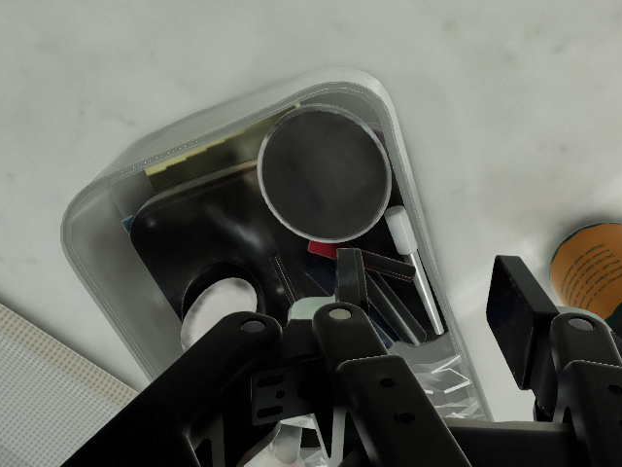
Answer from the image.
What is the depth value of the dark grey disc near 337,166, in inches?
9.2
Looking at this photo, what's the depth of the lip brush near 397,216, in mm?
248
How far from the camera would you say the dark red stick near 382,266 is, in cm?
25.0
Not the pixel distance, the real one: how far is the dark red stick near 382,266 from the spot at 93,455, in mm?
179
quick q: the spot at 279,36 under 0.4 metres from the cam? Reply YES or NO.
YES
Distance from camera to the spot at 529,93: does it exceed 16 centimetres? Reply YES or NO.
YES
